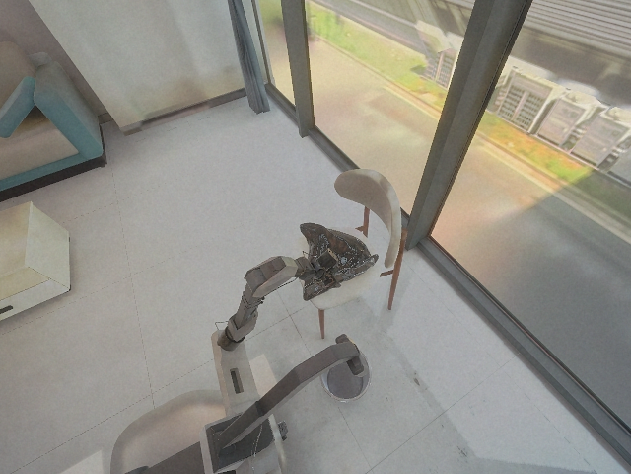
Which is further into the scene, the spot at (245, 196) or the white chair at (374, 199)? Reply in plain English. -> Between the spot at (245, 196) and the white chair at (374, 199), the more distant from the lens is the spot at (245, 196).
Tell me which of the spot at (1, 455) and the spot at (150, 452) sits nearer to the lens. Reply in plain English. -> Comparing the spot at (1, 455) with the spot at (150, 452), the nearer to the camera is the spot at (150, 452).
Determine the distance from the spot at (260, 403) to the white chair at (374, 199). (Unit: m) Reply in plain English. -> The distance separating the spot at (260, 403) and the white chair at (374, 199) is roughly 0.84 metres.
